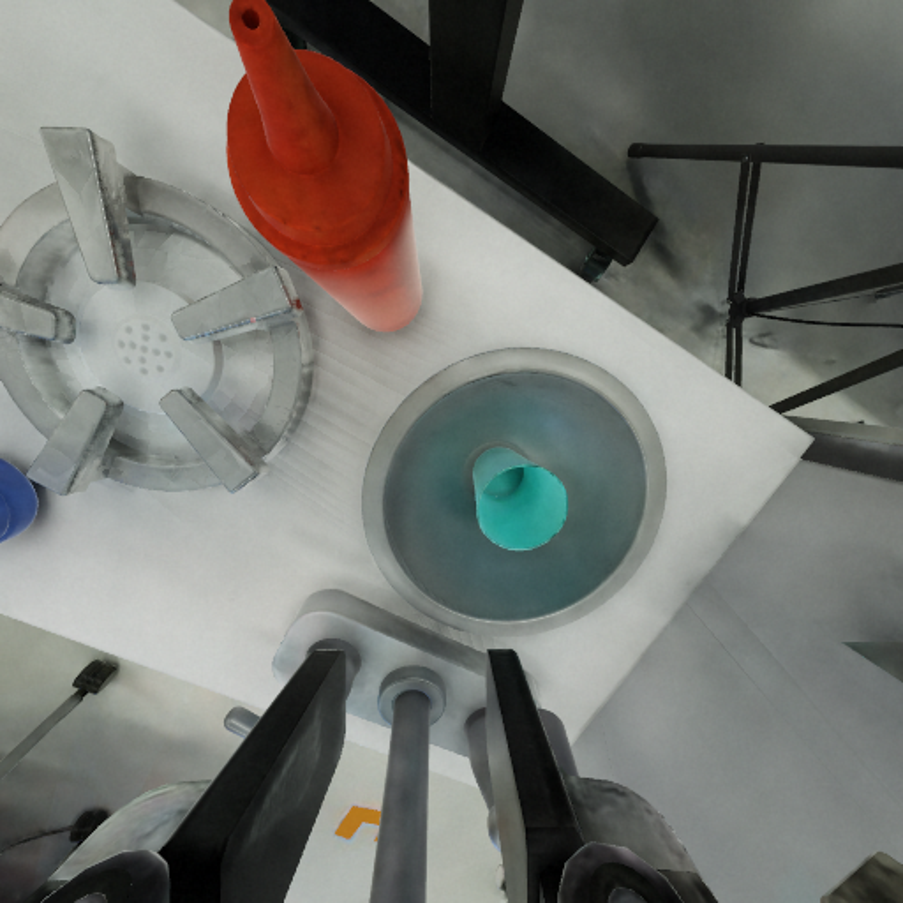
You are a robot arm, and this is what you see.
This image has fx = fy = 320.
To face the turquoise cup at (521,515) head-on, the hand should translate 5.2 cm right and 1.4 cm up.
When the red squeeze bottle at (390,291) and the sink bowl at (625,475) are compared by distance to the fingertips, the closer is the red squeeze bottle.
Relative to where the gripper currently aims, the spot at (863,739) lies 15.7 cm right and 5.0 cm down.
The horizontal and vertical correction to target the faucet at (410,782) is 0.9 cm left and 8.3 cm down.
Measured at the fingertips, my distance to the spot at (311,531) is 12.2 cm.
You point straight at the spot at (231,549) after moving 11.1 cm left and 0.2 cm up.
Along the tool axis, the turquoise cup at (521,515) sits beyond the tool tip by 13.2 cm.
